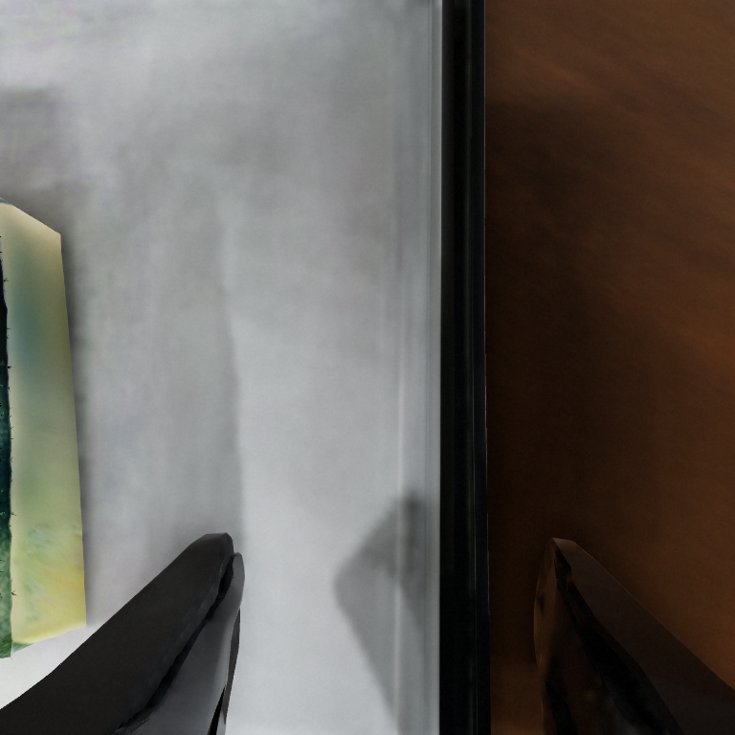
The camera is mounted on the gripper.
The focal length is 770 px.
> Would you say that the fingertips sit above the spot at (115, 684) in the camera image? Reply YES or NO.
YES
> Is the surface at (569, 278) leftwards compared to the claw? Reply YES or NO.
NO
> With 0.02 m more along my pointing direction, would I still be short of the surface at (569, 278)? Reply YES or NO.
YES
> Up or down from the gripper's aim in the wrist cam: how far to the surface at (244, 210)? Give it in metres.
Up by 0.032 m
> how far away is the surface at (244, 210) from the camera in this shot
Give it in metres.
0.125 m
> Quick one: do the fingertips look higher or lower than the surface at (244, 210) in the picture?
Lower
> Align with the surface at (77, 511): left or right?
Left
